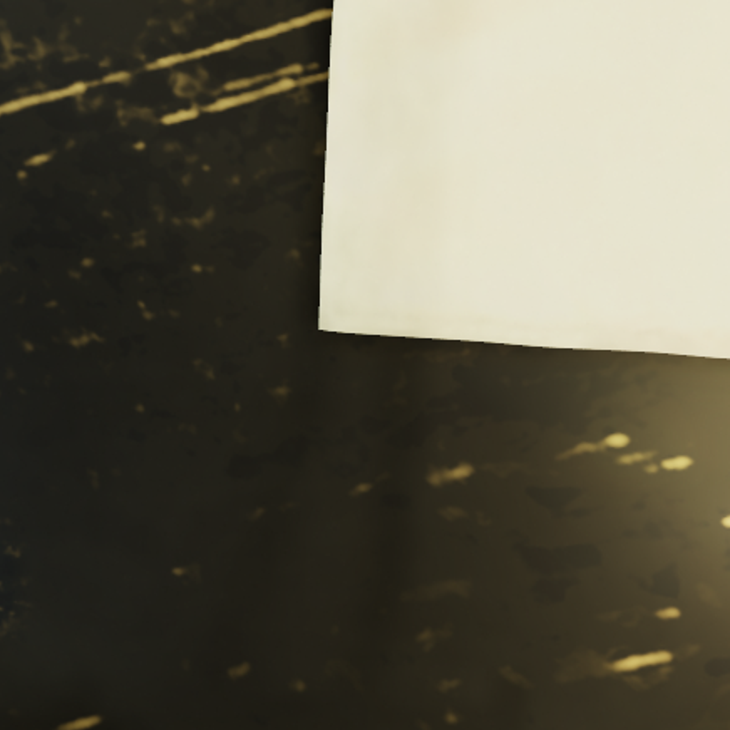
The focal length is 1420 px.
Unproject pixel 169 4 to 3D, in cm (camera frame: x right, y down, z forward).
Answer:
(-4.2, -7.8, 30.7)

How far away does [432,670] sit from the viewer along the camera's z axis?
1.128 feet

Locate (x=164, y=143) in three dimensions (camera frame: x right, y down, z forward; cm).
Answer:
(-4.4, -4.9, 31.4)

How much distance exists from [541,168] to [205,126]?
75 mm

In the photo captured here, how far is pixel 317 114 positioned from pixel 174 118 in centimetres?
3.1

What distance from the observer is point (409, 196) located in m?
0.312

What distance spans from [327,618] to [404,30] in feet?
0.455

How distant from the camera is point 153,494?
1.096ft

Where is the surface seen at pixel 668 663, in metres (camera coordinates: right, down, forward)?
(0.073, 0.072, 0.343)

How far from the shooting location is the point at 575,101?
1.011 ft

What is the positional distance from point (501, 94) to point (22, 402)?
13.0 cm

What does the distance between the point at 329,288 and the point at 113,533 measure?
0.079 m

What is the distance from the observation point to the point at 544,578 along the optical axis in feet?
1.108

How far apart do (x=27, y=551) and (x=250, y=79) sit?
12.3 cm

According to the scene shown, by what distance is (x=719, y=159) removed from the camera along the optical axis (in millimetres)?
311

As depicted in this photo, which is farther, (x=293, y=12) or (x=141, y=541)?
(x=141, y=541)

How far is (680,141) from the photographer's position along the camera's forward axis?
310 millimetres

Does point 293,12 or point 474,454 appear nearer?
point 293,12

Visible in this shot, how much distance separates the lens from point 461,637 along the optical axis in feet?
1.121

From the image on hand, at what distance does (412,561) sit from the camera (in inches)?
13.27

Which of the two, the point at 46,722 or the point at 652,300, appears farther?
the point at 46,722
